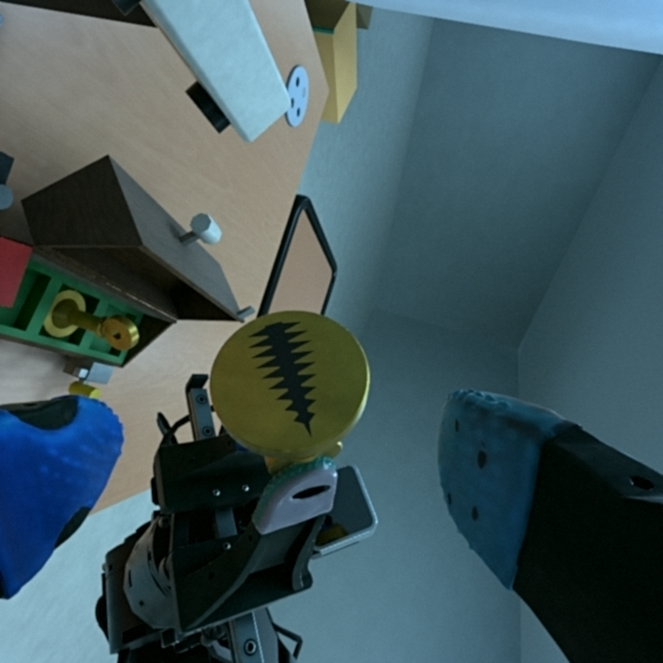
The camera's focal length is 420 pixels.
<question>What's the z-distance of the spot at <29, 336> from the camera (cm)?</question>
<answer>30.8 centimetres</answer>
<question>What's the z-distance of the white round disc @ <299, 105> from the camera (cm)?</question>
<answer>66.4 centimetres</answer>
<question>What's the z-distance of the fern seal @ <271, 404> from the camera (cm)?</question>
<answer>10.1 centimetres</answer>
<question>What's the z-distance of the spot at <247, 508> from the camera (cm)?</question>
<answer>22.3 centimetres</answer>
<question>What's the z-distance of the spot at <158, 417> from the camera (cm)?</question>
<answer>32.6 centimetres</answer>
<question>What's the z-distance of the spot at <107, 22> from the camera (cm)?</question>
<answer>31.7 centimetres</answer>
